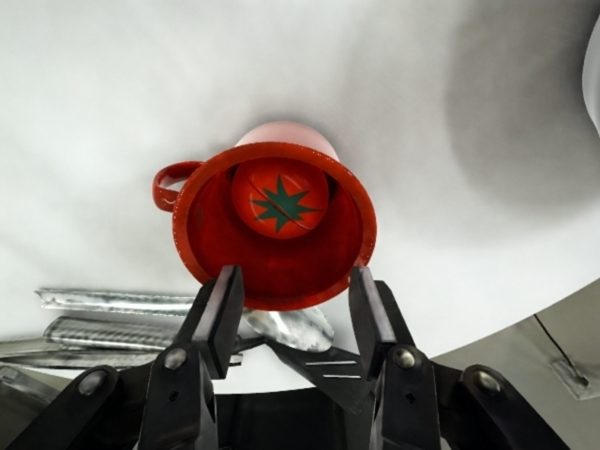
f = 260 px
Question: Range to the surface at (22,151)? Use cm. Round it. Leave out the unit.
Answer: 18

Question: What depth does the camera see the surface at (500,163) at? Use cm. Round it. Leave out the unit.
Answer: 18

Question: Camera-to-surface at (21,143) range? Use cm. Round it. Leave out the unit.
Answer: 18

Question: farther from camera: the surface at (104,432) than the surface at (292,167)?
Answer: nope

